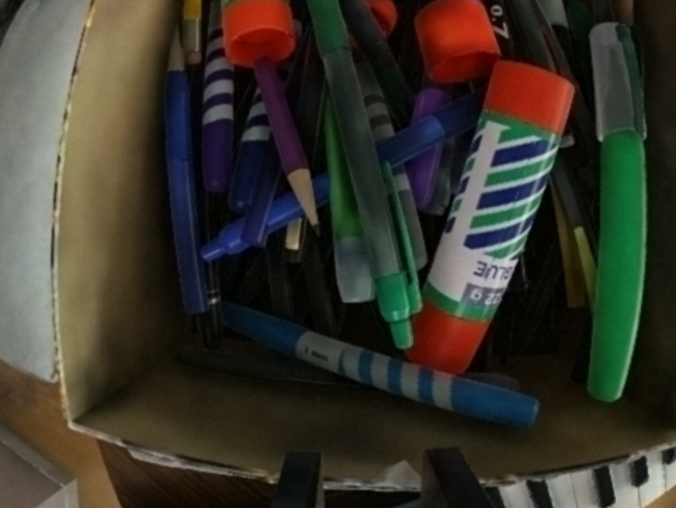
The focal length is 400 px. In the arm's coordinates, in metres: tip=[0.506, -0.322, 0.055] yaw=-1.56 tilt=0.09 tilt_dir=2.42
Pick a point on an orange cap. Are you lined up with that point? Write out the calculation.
Orange cap: pixel (465, 42)
Going straight down, the gripper lands at: (372, 386)
Error right in the picture ≈ 0.029 m
Error up in the picture ≈ 0.111 m
Picture right, in the arm's axes = (cos(yaw), sin(yaw)) = (cos(-1.56), sin(-1.56)) = (0.011, -1.000)
Picture up, in the arm's axes = (-sin(yaw), cos(yaw)) = (1.000, 0.011)
Move = error right × picture right + error up × picture up = 0.029 × (0.011, -1.000) + 0.111 × (1.000, 0.011) = (0.111, -0.028) m
Target = tip + move = (0.506, -0.322) + (0.111, -0.028) = (0.617, -0.350) m
Distance to move = √(0.111² + (-0.028)²) = 0.114 m
Lined up (within 0.02 m)? 0.114 ≥ 0.02, so no
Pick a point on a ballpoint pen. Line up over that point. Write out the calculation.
Ballpoint pen: pixel (333, 27)
Going straight down, the gripper lands at: (372, 386)
Error right in the picture ≈ -0.012 m
Error up in the picture ≈ 0.119 m
Picture right, in the arm's axes = (cos(yaw), sin(yaw)) = (cos(-1.56), sin(-1.56)) = (0.011, -1.000)
Picture up, in the arm's axes = (-sin(yaw), cos(yaw)) = (1.000, 0.011)
Move = error right × picture right + error up × picture up = -0.012 × (0.011, -1.000) + 0.119 × (1.000, 0.011) = (0.119, 0.013) m
Target = tip + move = (0.506, -0.322) + (0.119, 0.013) = (0.625, -0.309) m
Distance to move = √(0.119² + 0.013²) = 0.120 m
Lined up already (within 0.02 m)? 0.120 ≥ 0.02, so no
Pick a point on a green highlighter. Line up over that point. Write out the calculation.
Green highlighter: pixel (627, 266)
Going straight down, the gripper lands at: (372, 386)
Error right in the picture ≈ 0.077 m
Error up in the picture ≈ 0.042 m
Picture right, in the arm's axes = (cos(yaw), sin(yaw)) = (cos(-1.56), sin(-1.56)) = (0.011, -1.000)
Picture up, in the arm's axes = (-sin(yaw), cos(yaw)) = (1.000, 0.011)
Move = error right × picture right + error up × picture up = 0.077 × (0.011, -1.000) + 0.042 × (1.000, 0.011) = (0.043, -0.077) m
Target = tip + move = (0.506, -0.322) + (0.043, -0.077) = (0.549, -0.399) m
Distance to move = √(0.043² + (-0.077)²) = 0.088 m
Lined up already (within 0.02 m)? 0.088 ≥ 0.02, so no
